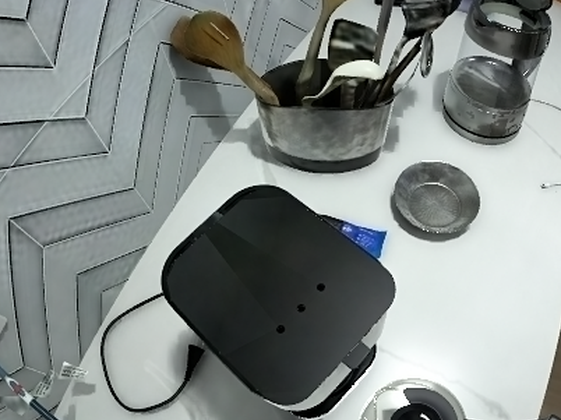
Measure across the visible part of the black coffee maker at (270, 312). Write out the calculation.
Real size ≈ 13.7 cm
Opposite edges: (222, 361), (347, 236)
Size in the image = √((347 - 222)² + (361 - 236)²) = 177 px
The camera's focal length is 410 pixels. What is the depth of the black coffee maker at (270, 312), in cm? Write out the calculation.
Distance = focal length × real size / size in the image = 410 × 13.7 / 177 = 31.7 cm
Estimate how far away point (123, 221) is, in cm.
54.7
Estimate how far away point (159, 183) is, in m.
0.600
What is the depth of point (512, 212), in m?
0.625
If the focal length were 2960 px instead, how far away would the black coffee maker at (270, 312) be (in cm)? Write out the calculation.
Distance = focal length × real size / size in the image = 2960 × 13.7 / 177 = 229.1 cm
